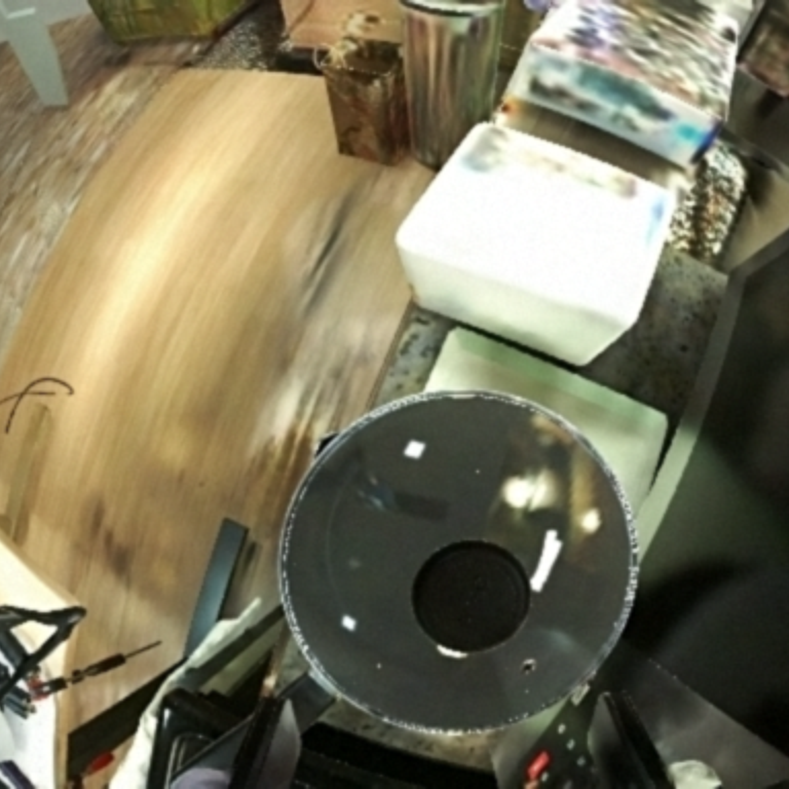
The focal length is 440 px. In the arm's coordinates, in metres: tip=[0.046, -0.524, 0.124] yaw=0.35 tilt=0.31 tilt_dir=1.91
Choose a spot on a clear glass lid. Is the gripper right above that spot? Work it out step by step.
Clear glass lid: pixel (471, 508)
Spot straight below the gripper: (437, 627)
Error right in the picture ≈ 0.017 m
Error up in the picture ≈ 0.050 m
Picture right, in the arm's axes = (cos(yaw), sin(yaw)) = (cos(0.35), sin(0.35)) = (0.939, 0.343)
Picture up, in the arm's axes = (-sin(yaw), cos(yaw)) = (-0.343, 0.939)
Move = error right × picture right + error up × picture up = 0.017 × (0.939, 0.343) + 0.050 × (-0.343, 0.939) = (-0.001, 0.053) m
Goal = tip + move = (0.046, -0.524) + (-0.001, 0.053) = (0.045, -0.471) m
Length of the move = √((-0.001)² + 0.053²) = 0.053 m
Lined up (within 0.02 m)? 0.053 ≥ 0.02, so no
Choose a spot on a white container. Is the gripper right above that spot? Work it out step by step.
White container: pixel (545, 288)
Spot straight below the gripper: (437, 627)
Error right in the picture ≈ 0.068 m
Error up in the picture ≈ 0.178 m
Picture right, in the arm's axes = (cos(yaw), sin(yaw)) = (cos(0.35), sin(0.35)) = (0.939, 0.343)
Picture up, in the arm's axes = (-sin(yaw), cos(yaw)) = (-0.343, 0.939)
Move = error right × picture right + error up × picture up = 0.068 × (0.939, 0.343) + 0.178 × (-0.343, 0.939) = (0.003, 0.190) m
Goal = tip + move = (0.046, -0.524) + (0.003, 0.190) = (0.049, -0.334) m
Length of the move = √(0.003² + 0.190²) = 0.190 m
Lined up (within 0.02 m)? 0.190 ≥ 0.02, so no
